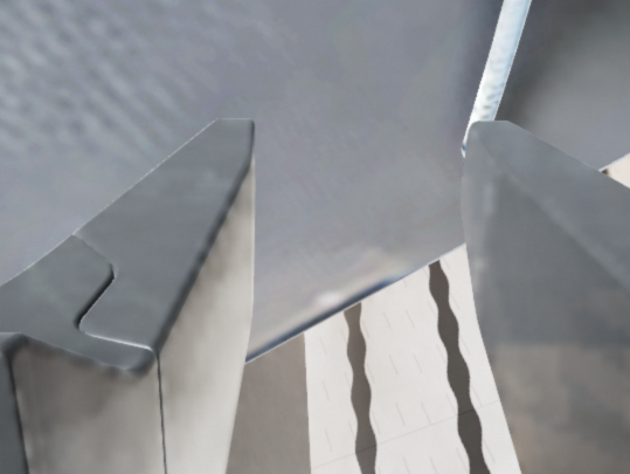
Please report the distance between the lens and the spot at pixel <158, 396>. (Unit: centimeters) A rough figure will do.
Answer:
6 centimeters
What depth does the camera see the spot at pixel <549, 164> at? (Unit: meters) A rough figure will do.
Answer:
0.09 meters
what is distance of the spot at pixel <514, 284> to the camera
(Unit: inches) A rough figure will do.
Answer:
4 inches
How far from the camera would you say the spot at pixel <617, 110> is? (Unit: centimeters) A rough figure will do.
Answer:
17 centimeters
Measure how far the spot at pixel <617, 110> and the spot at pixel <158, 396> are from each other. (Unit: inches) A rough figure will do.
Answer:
5 inches
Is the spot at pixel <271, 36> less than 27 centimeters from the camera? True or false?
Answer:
true
